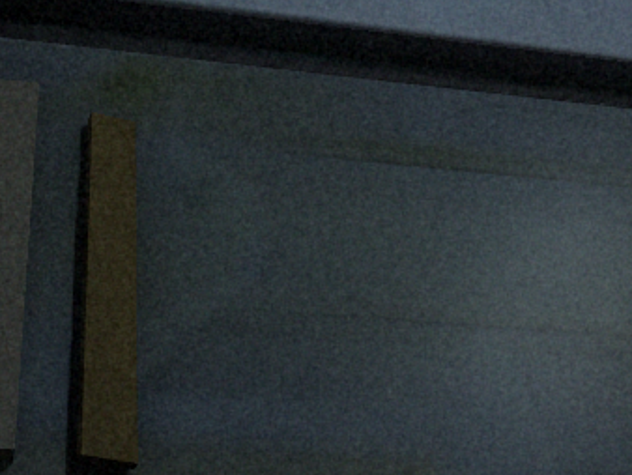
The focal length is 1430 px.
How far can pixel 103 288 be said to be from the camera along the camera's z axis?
11.68 inches

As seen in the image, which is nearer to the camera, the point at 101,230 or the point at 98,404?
the point at 98,404

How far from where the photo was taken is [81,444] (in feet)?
0.91

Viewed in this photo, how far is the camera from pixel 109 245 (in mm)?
303

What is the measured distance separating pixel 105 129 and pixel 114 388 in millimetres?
64

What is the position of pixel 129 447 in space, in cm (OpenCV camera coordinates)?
(-3.6, 4.1, 27.9)

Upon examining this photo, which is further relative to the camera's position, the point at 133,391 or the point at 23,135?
the point at 23,135

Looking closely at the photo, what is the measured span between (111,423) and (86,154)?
6.6 centimetres

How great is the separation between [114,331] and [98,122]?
0.173 feet

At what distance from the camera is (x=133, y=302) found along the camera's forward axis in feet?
0.97

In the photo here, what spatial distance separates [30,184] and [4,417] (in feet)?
0.18

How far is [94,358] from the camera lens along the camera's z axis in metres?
0.29

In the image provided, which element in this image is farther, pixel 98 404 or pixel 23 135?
pixel 23 135

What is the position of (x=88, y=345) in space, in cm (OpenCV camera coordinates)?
(-4.6, 2.2, 28.9)

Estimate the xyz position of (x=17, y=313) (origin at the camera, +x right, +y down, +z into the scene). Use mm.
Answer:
(-60, 15, 289)

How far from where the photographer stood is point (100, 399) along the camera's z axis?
0.28 m

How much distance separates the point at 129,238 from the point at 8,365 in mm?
40

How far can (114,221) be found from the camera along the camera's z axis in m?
0.31

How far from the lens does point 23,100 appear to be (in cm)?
31.7

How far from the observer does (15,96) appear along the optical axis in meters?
0.32
